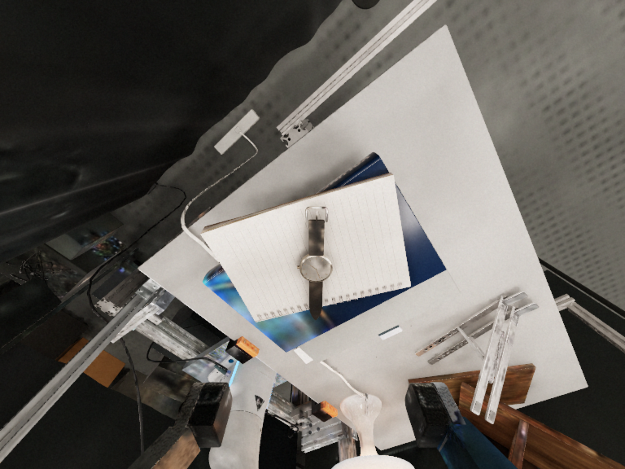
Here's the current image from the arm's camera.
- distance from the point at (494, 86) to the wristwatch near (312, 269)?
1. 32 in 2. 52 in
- 2
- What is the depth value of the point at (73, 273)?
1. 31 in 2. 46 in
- 2
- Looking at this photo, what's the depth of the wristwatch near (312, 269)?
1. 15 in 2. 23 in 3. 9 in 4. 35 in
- 3
